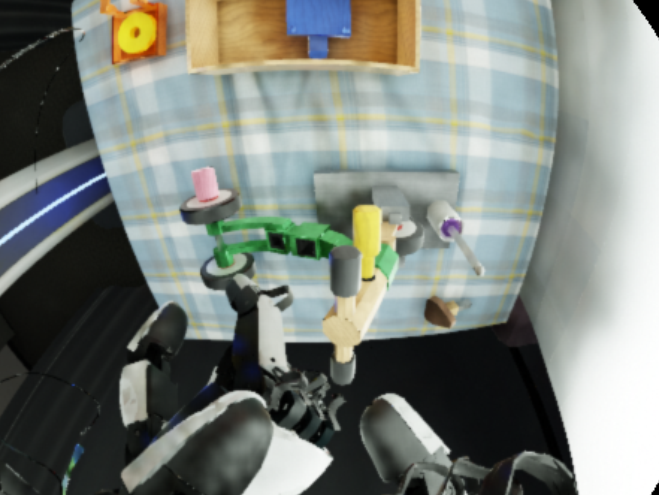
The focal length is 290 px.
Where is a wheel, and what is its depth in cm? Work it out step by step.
Location: (199, 210)
Opposite edges: (180, 216), (240, 198)
Size in the image = sqrt((240 - 180)**2 + (216 - 198)**2) = 63 px
Actual size ~ 5.4 cm
Depth = focal length * actual size / size in the image = 290 * 5.4 / 63 = 24.9 cm
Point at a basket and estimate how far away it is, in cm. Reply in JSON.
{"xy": [160, 39], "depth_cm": 20.2}
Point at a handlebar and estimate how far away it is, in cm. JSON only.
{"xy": [345, 287], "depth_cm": 13.4}
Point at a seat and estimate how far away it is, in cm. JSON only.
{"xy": [438, 316], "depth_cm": 32.2}
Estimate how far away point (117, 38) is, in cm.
20.0
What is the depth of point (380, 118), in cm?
23.8
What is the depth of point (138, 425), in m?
0.135
